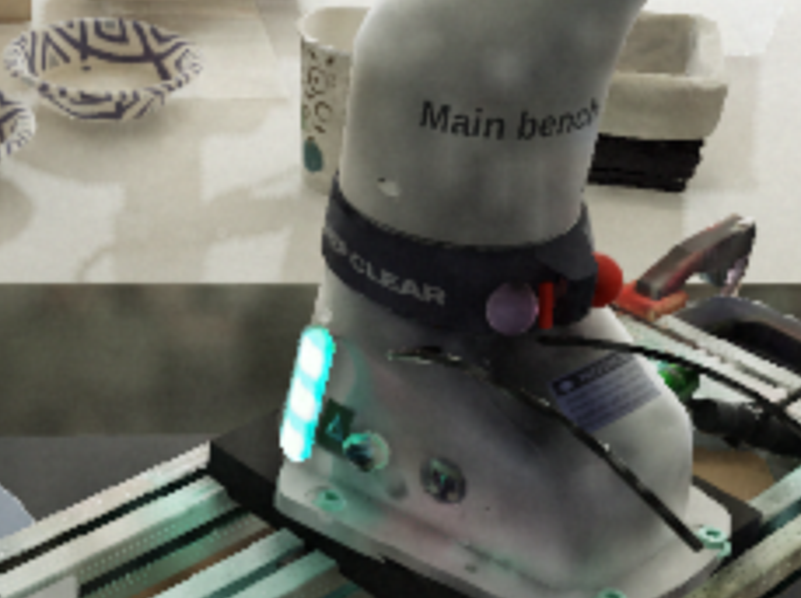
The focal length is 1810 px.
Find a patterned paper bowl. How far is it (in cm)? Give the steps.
Location: (113, 50)
Edges: (4, 69), (201, 69)
Apparent size = 201 - 4 = 197 px
Real size ≈ 14.6 cm
Depth = focal length · real size / apparent size = 1810 · 14.6 / 197 = 134.1 cm
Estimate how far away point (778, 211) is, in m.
1.282
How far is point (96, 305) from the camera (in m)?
1.154
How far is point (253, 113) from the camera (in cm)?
137.9
